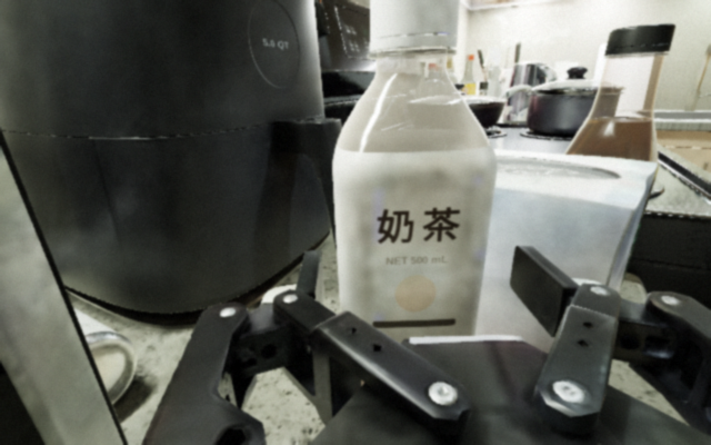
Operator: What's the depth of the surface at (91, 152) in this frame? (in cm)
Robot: Roughly 23.6 cm from the viewpoint.
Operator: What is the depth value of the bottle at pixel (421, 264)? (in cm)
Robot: 12.3 cm.
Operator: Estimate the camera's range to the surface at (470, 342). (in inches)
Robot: It's 3.7 in away.
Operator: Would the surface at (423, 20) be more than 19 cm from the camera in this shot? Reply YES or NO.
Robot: NO
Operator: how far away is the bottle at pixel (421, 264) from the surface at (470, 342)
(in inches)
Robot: I'd say 1.3 in.
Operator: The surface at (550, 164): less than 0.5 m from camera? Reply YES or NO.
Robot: YES
